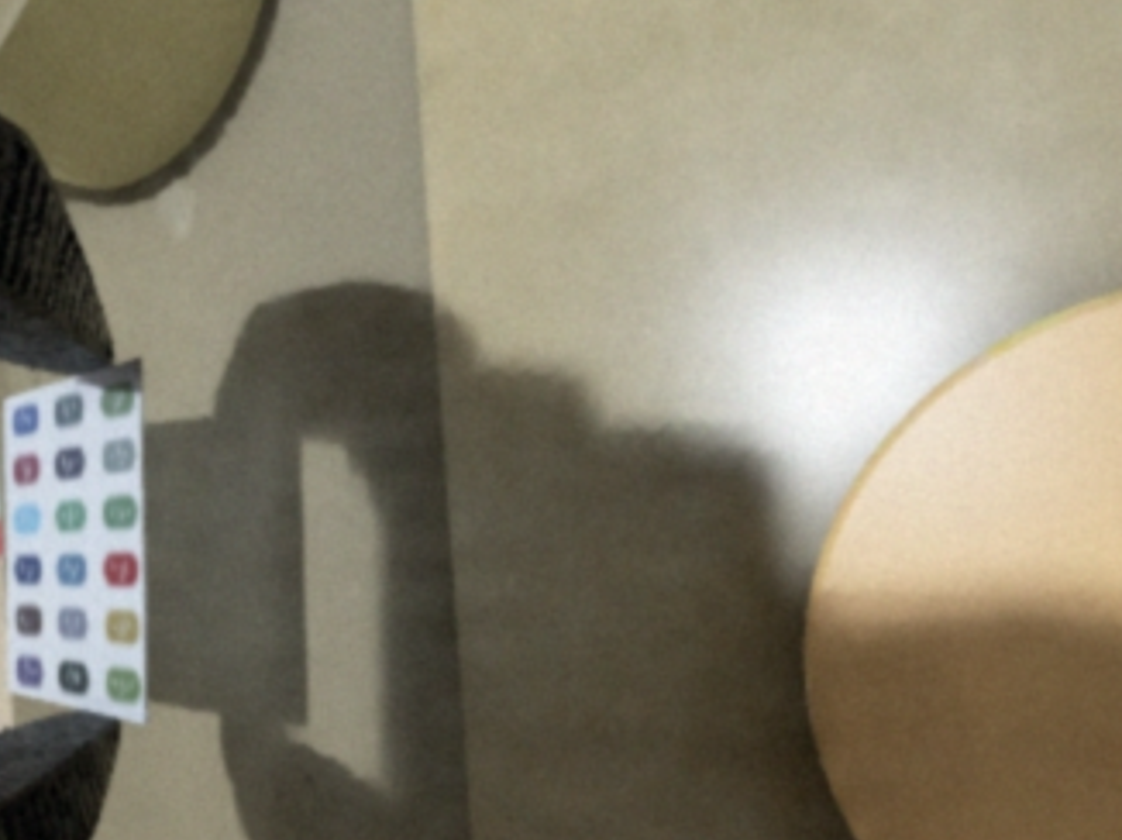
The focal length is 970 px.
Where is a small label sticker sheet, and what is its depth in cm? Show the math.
Pixel: (67, 456)
Endpoints: (73, 378), (78, 708)
Size in pixels = √((78 - 73)² + (708 - 378)²) = 330 px
Actual size ≈ 6.4 cm
Distance from the camera = focal length · actual size / size in pixels = 970 · 6.4 / 330 = 18.8 cm
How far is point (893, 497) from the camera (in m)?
0.13
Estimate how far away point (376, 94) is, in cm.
19.3
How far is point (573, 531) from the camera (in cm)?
16.9
